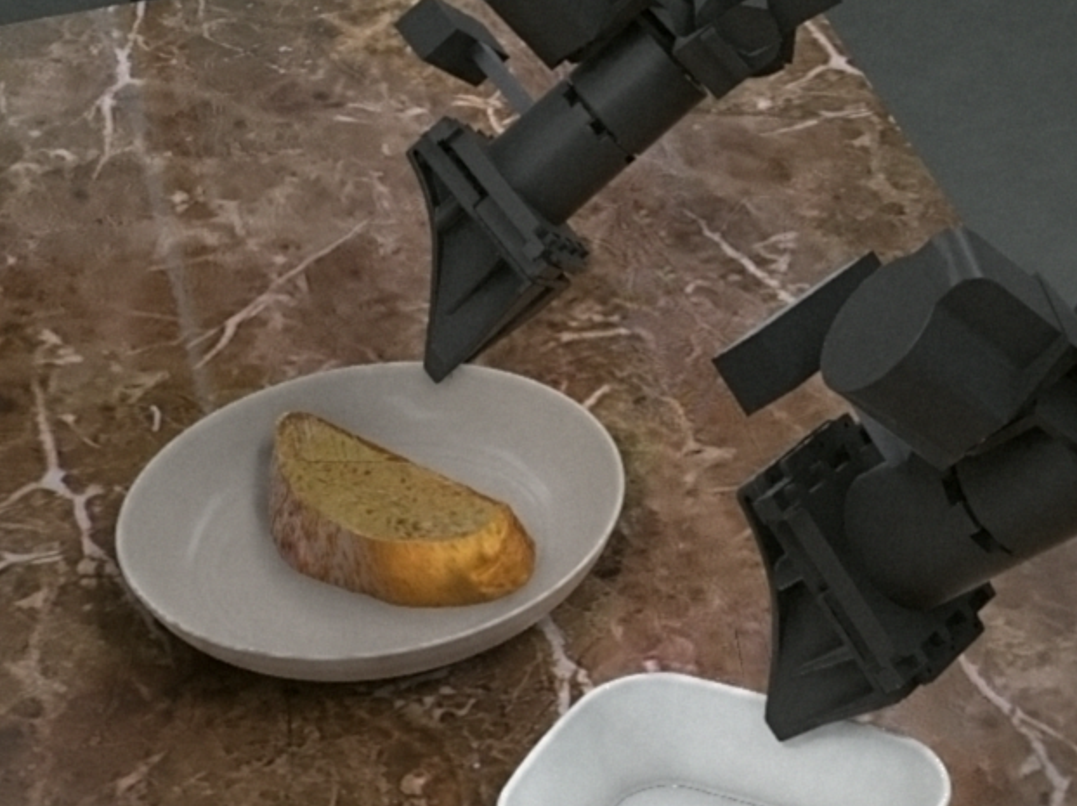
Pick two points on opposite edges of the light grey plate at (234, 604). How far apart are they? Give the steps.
Real span: about 25.0 cm
Edges: (120, 563), (624, 479)
Span in the image = sqrt((624 - 120)^2 + (563 - 479)^2) = 511 px
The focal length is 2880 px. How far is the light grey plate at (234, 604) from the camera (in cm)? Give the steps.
Distance from the camera = focal length * real span / span in the image = 2880 * 25.0 / 511 = 140.9 cm
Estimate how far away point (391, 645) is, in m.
1.369
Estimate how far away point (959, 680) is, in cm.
131.5
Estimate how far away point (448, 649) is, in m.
1.323
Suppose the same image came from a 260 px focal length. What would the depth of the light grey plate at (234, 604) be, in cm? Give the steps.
Distance from the camera = focal length * real span / span in the image = 260 * 25.0 / 511 = 12.7 cm
